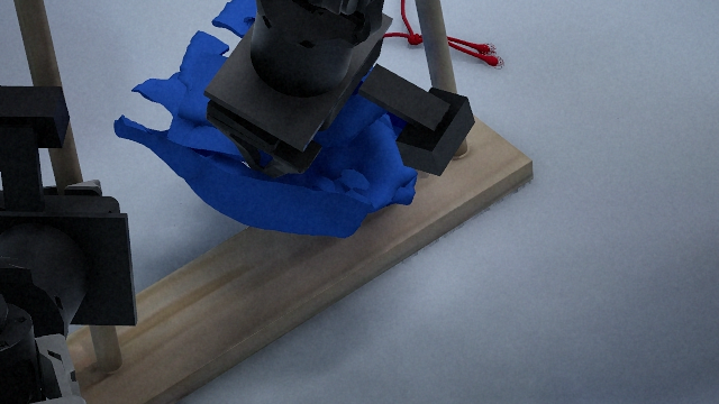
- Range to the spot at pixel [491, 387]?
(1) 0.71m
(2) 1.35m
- (2)
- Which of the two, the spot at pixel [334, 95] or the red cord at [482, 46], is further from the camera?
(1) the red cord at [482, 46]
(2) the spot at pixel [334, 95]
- (1)
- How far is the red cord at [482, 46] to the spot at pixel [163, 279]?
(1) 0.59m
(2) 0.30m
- (2)
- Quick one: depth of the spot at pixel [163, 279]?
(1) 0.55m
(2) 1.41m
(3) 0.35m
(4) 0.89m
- (2)
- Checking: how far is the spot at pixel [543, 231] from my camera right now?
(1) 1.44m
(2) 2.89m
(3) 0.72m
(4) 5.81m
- (1)
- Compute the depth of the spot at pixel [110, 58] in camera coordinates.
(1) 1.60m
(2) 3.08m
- (1)
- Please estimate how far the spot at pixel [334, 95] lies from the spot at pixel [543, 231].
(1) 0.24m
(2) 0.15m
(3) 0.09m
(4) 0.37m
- (1)
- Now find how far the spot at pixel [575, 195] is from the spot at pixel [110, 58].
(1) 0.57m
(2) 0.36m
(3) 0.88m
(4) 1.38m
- (2)
